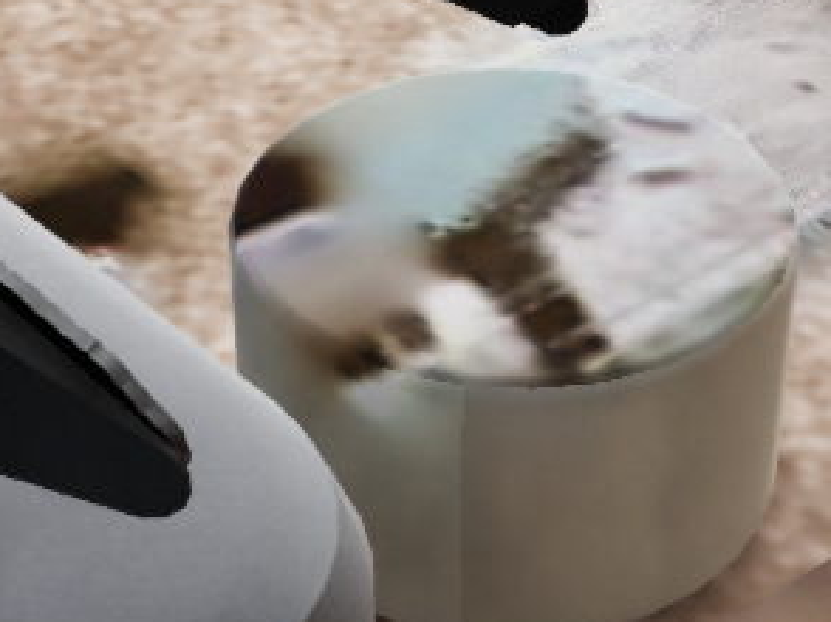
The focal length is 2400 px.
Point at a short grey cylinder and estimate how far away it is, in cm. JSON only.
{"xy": [541, 408], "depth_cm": 133.2}
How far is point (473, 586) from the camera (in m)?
1.410
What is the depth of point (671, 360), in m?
1.348
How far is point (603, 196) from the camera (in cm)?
147.8
